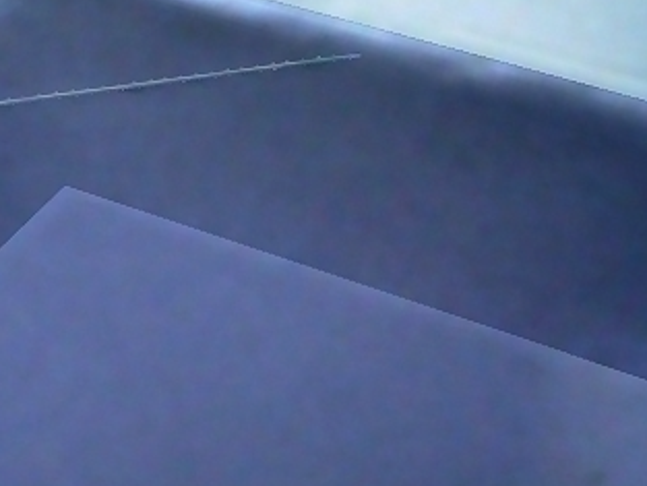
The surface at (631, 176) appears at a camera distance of 0.313 metres.
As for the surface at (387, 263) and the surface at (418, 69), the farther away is the surface at (418, 69).
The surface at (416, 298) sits 0.280 metres from the camera.
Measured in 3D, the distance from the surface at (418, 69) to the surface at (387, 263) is 0.057 metres.
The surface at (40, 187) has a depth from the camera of 0.287 metres.
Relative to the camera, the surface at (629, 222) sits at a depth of 0.303 metres.
